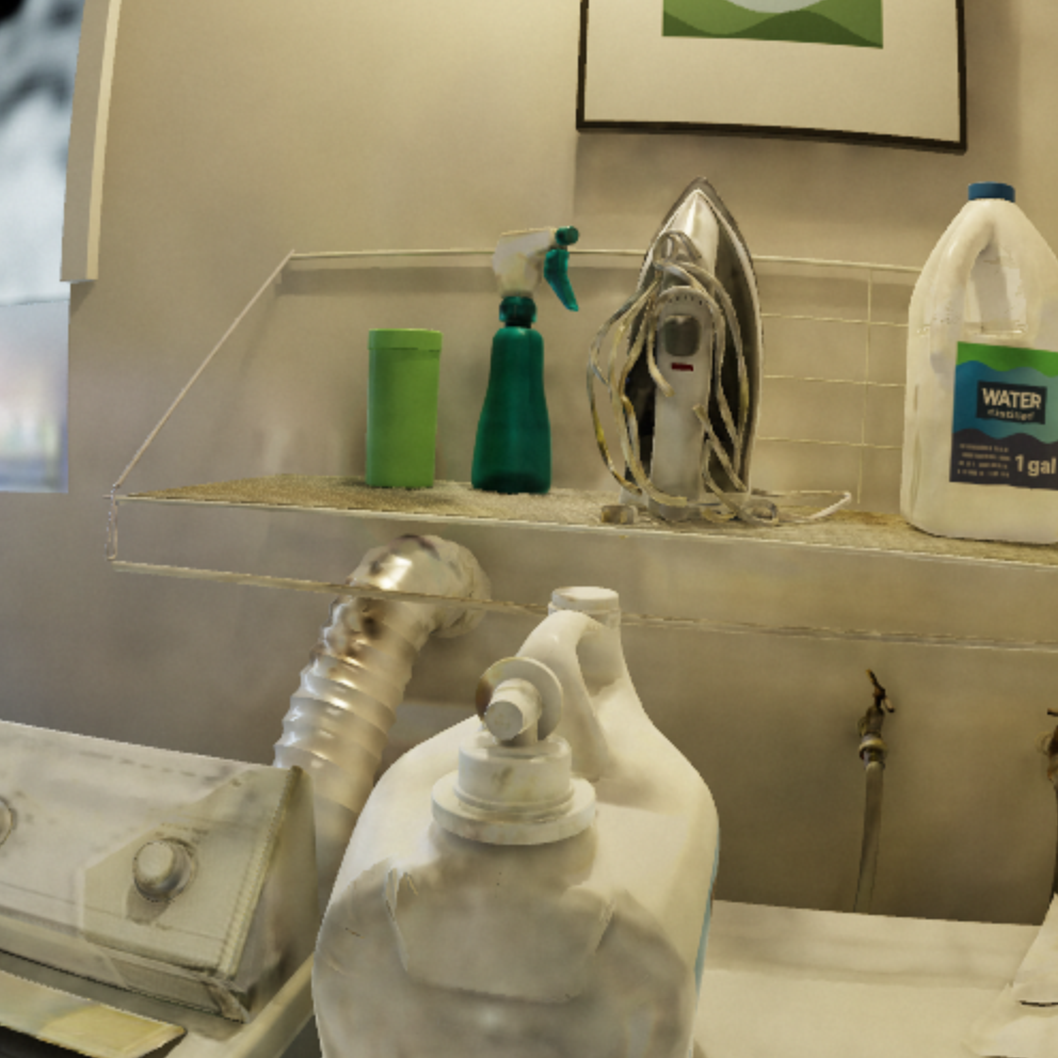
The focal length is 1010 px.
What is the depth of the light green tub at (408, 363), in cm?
88.4
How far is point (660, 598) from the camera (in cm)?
97.2
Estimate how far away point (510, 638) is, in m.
1.01
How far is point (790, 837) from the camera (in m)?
0.99
